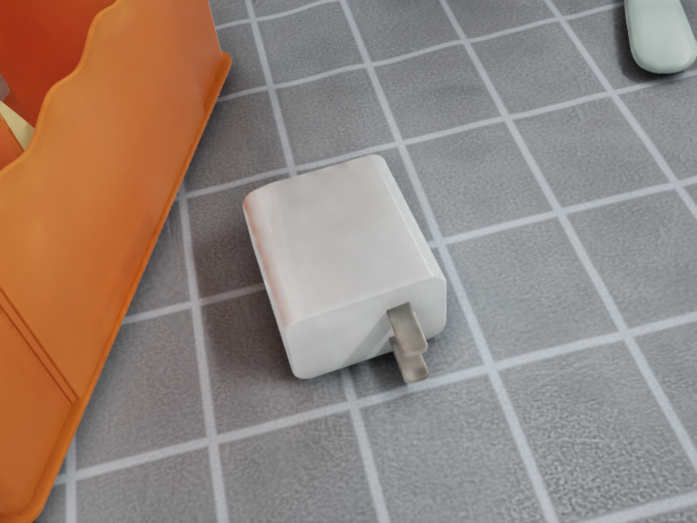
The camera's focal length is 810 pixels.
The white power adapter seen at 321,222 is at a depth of 0.222 metres.
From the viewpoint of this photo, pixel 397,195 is 0.227 metres away.
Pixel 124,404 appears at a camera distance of 0.227 metres.
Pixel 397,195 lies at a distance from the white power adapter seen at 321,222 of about 0.023 metres.
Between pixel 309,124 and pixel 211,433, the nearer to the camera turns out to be pixel 211,433.
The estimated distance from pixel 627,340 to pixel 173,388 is 0.127 metres.
